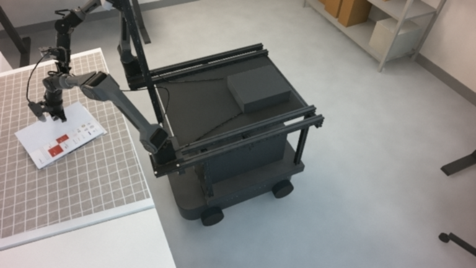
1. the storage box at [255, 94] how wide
Around 0.27 m across.
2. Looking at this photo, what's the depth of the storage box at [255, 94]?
Its depth is about 1.47 m.
